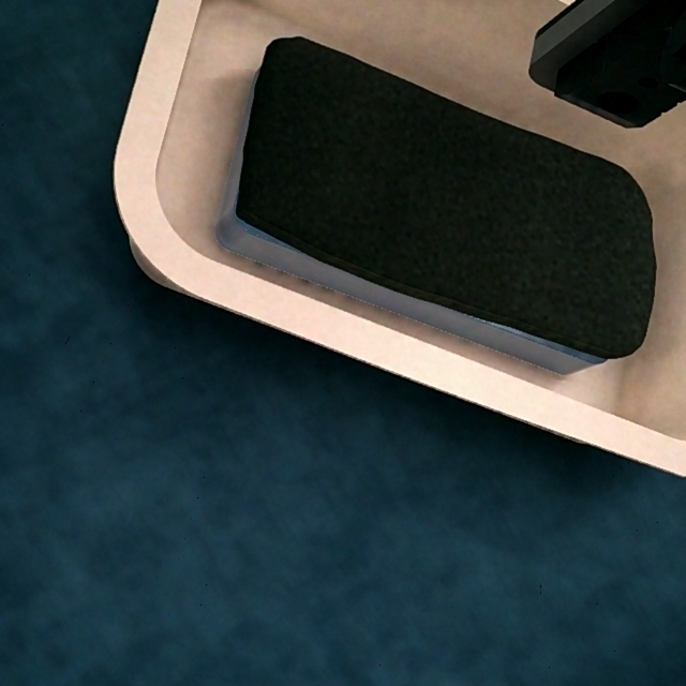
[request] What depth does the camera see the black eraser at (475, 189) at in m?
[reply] roughly 0.390 m
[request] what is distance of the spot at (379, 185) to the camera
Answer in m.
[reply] roughly 0.378 m
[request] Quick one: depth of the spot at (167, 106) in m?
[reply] roughly 0.334 m
